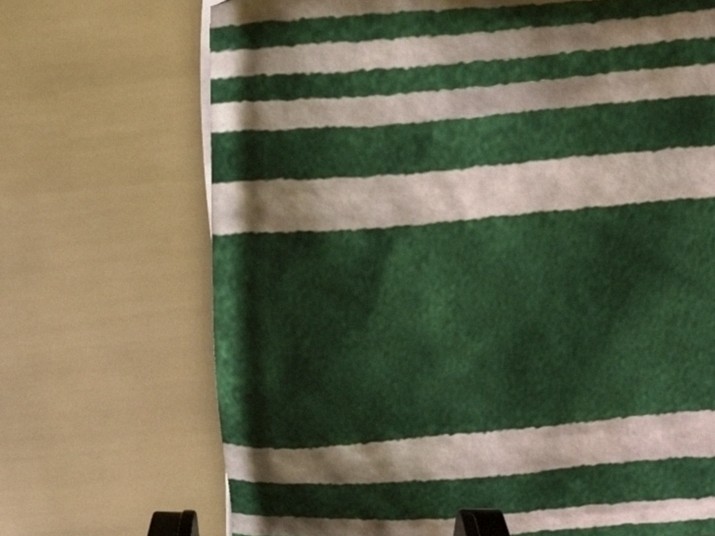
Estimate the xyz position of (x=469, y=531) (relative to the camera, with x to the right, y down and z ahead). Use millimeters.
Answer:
(17, 40, 103)

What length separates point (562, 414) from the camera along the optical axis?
0.564 ft

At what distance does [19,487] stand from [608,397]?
0.155 meters

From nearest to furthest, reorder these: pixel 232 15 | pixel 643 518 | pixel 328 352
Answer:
pixel 232 15
pixel 328 352
pixel 643 518

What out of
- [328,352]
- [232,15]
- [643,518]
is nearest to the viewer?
[232,15]

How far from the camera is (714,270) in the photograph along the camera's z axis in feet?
0.542

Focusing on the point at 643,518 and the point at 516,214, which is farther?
the point at 643,518

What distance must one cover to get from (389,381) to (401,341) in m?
0.011

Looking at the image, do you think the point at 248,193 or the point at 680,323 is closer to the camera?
the point at 248,193

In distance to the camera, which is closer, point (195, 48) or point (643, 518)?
point (195, 48)

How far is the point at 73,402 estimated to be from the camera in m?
0.166

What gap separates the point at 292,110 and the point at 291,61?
1.1 centimetres

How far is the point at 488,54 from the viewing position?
145 mm

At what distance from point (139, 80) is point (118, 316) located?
0.058 metres

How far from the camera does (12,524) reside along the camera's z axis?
0.173 m

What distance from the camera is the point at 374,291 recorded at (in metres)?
0.158

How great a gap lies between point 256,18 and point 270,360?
0.079 meters

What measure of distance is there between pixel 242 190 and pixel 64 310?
56 mm

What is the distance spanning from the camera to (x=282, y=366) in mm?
160

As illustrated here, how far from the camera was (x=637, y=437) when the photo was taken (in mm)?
176

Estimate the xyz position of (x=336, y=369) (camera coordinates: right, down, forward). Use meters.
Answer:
(-0.005, 0.025, 0.162)

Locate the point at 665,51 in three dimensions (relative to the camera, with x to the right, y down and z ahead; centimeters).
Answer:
(6.8, -4.8, 14.9)

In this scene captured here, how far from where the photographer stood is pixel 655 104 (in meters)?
0.152
